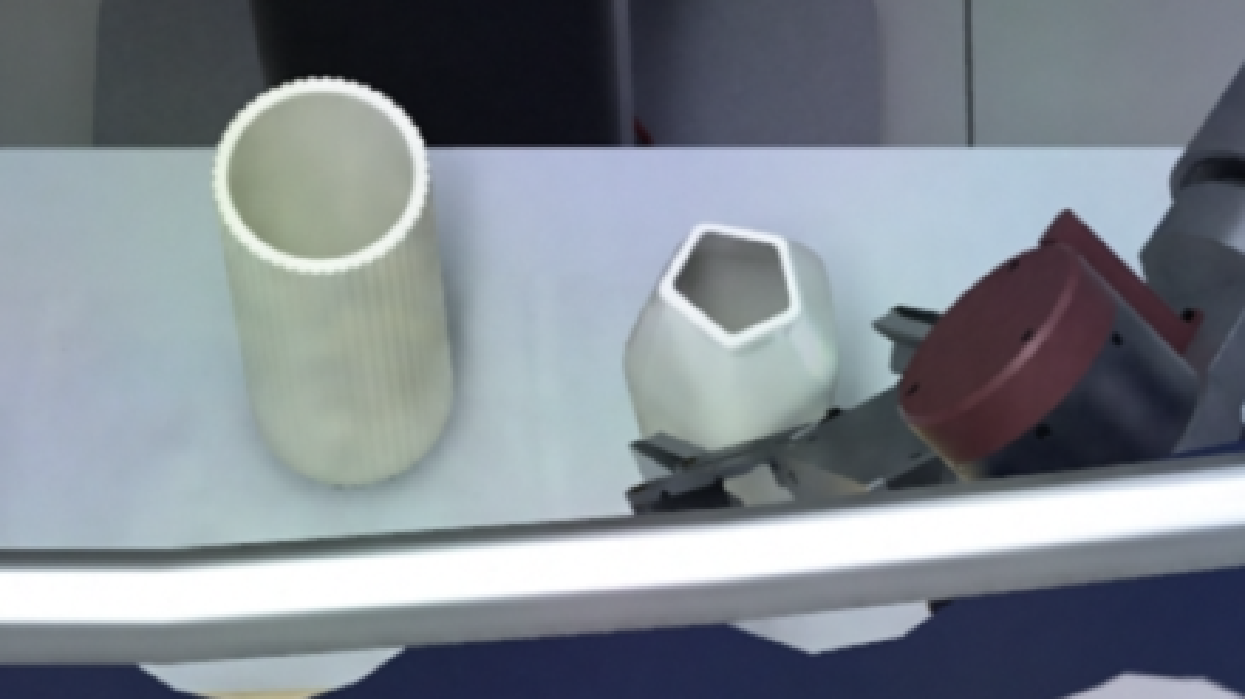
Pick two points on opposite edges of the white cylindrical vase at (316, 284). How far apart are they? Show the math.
Physical size ≈ 7.6 cm
Opposite edges: (232, 298), (441, 264)
Size in the image = √((441 − 232)² + (298 − 264)²) = 212 px
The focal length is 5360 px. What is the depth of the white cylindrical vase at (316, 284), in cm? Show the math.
Depth = focal length × physical size ÷ size in the image = 5360 × 7.6 ÷ 212 = 192.2 cm
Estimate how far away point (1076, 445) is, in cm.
143.5
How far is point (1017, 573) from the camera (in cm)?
81.3
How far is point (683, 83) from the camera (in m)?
2.896
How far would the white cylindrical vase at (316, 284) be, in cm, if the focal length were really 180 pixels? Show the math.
Depth = focal length × physical size ÷ size in the image = 180 × 7.6 ÷ 212 = 6.5 cm
